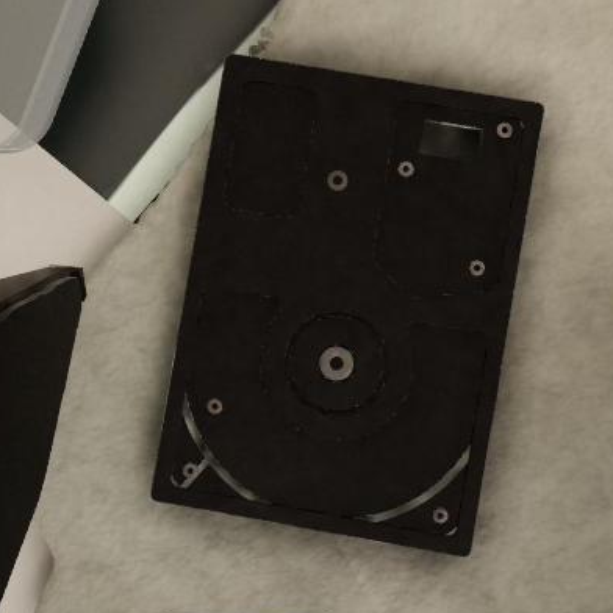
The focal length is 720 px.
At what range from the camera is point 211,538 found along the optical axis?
0.548ft

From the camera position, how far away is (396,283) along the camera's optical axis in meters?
0.154

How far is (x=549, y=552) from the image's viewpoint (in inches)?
6.47

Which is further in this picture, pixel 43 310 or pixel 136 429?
pixel 136 429

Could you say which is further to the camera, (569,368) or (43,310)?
(569,368)

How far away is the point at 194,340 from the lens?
15.6 cm

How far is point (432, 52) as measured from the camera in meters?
0.159

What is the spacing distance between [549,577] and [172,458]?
3.47 inches

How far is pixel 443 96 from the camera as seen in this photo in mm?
152

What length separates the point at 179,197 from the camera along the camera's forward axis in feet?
0.538

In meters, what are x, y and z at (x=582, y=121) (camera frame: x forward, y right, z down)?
(0.157, 0.061, -0.041)

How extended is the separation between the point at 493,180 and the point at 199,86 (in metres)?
0.073

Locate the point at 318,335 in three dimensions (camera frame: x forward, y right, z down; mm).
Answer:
(155, 2, 6)

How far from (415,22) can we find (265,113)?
40 mm

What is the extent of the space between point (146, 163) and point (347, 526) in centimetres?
9.6

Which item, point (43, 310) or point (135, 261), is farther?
point (135, 261)

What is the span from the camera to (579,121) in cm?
15.7
